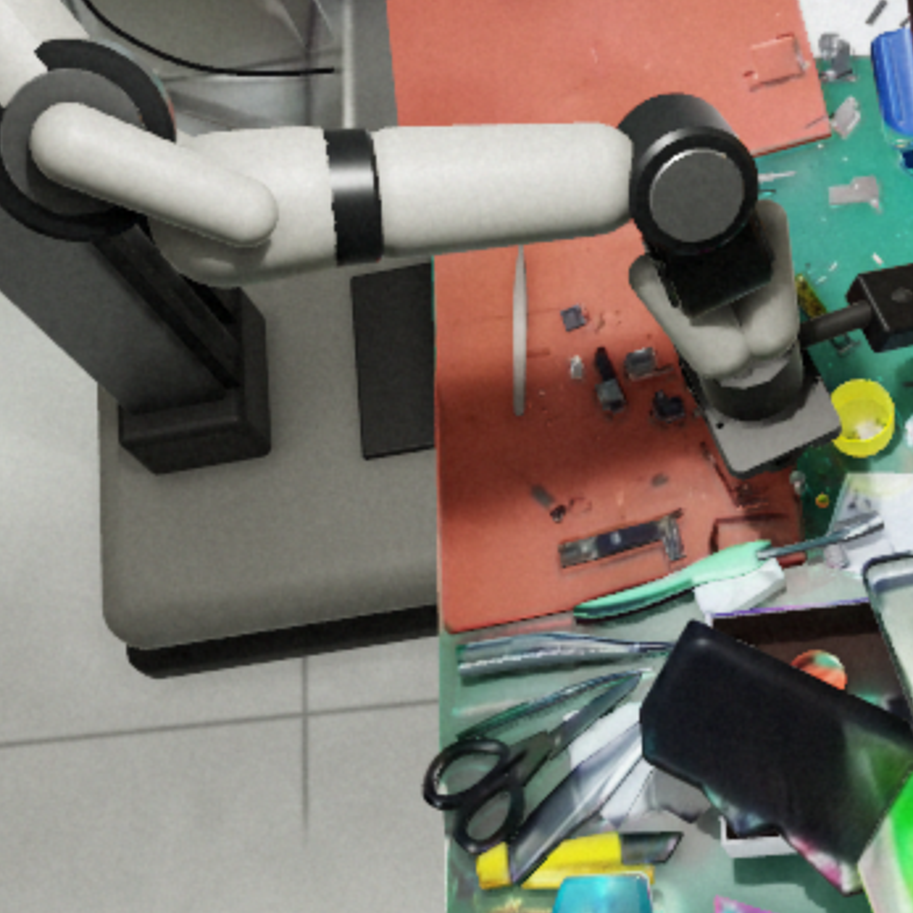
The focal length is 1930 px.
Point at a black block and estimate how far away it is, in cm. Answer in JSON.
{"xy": [772, 722], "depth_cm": 107.7}
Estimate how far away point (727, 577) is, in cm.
114.3
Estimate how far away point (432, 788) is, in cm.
114.9
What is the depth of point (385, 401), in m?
1.89
